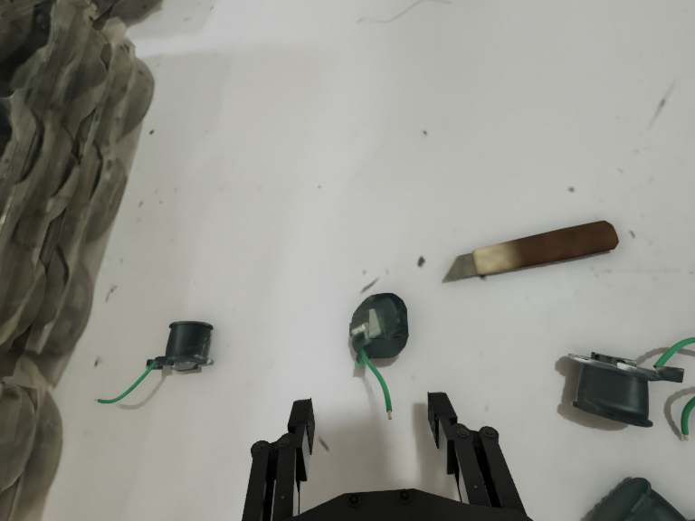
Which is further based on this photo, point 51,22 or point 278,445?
point 51,22

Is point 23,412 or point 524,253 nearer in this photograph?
point 524,253

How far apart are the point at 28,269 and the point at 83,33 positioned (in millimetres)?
257

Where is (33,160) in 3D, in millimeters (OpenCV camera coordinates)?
(-307, -98, 321)

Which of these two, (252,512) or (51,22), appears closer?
(252,512)

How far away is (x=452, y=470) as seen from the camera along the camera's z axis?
0.446 ft

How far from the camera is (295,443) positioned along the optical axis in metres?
0.134

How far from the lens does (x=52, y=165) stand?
13.25 inches

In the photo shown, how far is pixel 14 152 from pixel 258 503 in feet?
1.267

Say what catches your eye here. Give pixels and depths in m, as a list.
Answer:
- dark flanged cylinder (186,342): 0.239 m

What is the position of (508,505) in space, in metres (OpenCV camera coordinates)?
(0.052, 0.079, 0.105)

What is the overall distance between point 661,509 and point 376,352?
0.457 ft

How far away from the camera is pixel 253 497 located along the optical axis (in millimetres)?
114

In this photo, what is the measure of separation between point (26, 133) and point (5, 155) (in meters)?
0.085

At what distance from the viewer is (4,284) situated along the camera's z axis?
0.296 m

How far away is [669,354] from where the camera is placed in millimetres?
151

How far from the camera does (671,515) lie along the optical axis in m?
0.141

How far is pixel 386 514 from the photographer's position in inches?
4.02
